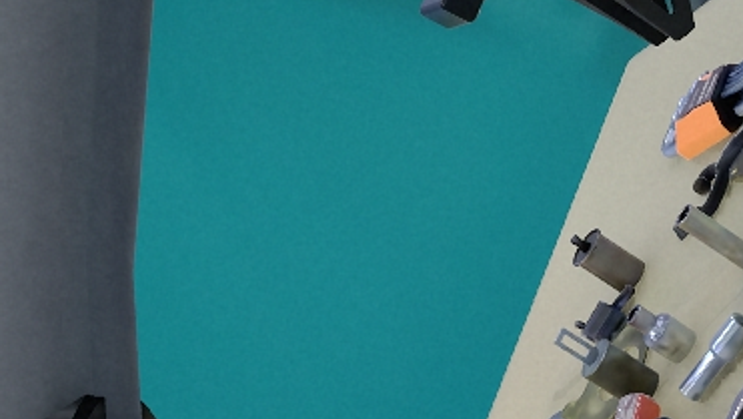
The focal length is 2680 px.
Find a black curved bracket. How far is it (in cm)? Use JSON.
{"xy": [701, 189], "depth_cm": 163.9}
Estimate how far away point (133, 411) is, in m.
0.805
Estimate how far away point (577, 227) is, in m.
1.827
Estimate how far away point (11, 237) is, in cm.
79.2
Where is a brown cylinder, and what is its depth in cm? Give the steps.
Pixel: (609, 265)
Opposite edges: (571, 238), (640, 279)
Span in pixels = √((640 − 571)² + (279 − 238)²) = 80 px
Physical span ≈ 5.0 cm
Depth = focal length × physical span ÷ span in pixels = 2680 × 5.0 ÷ 80 = 167.5 cm
